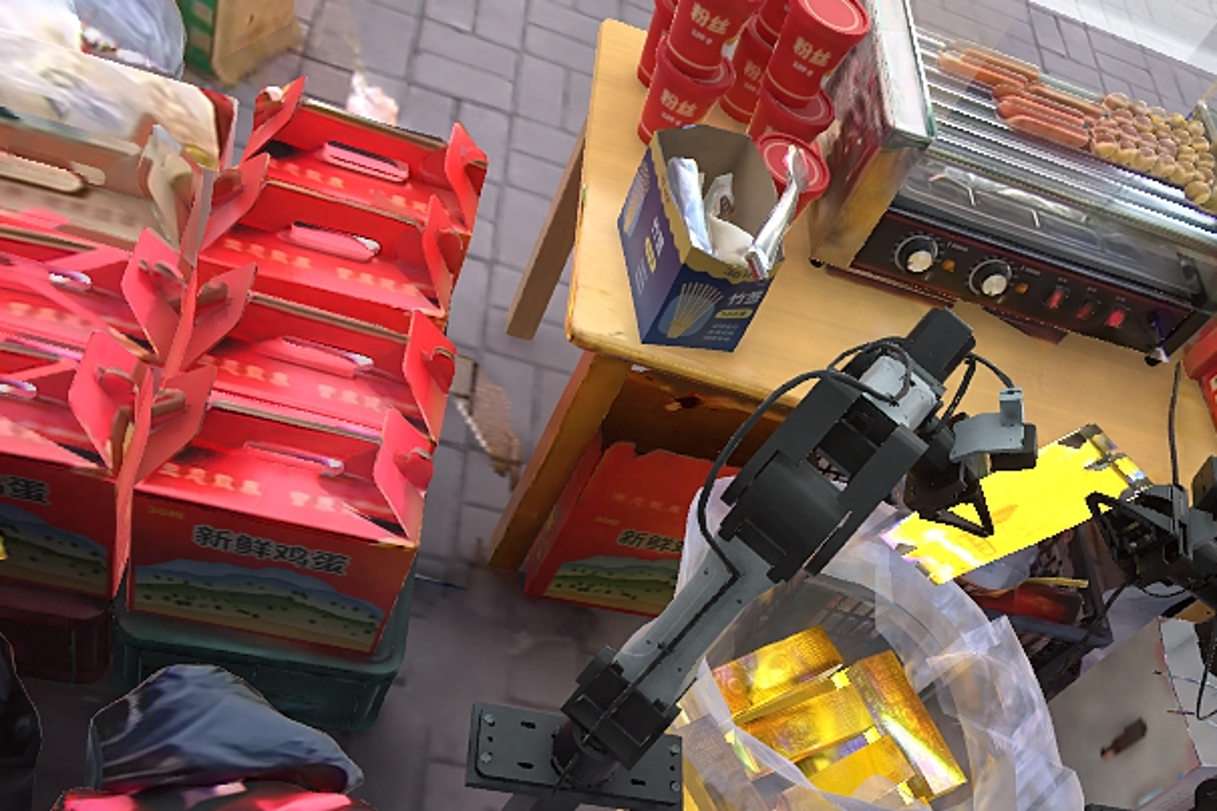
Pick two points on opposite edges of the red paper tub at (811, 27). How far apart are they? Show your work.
Actual span: about 8.0 cm
Edge pixels: (780, 30), (842, 61)
Span in the image = sqrt((842 - 780)^2 + (61 - 30)^2) = 69 px
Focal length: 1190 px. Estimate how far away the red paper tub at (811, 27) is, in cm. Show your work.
Depth = focal length * actual span / span in the image = 1190 * 8.0 / 69 = 138.0 cm
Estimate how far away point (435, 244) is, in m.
1.364
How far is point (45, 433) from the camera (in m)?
1.120
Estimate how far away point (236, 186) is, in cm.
130.2
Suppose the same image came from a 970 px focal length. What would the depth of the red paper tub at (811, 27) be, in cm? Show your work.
Depth = focal length * actual span / span in the image = 970 * 8.0 / 69 = 112.5 cm
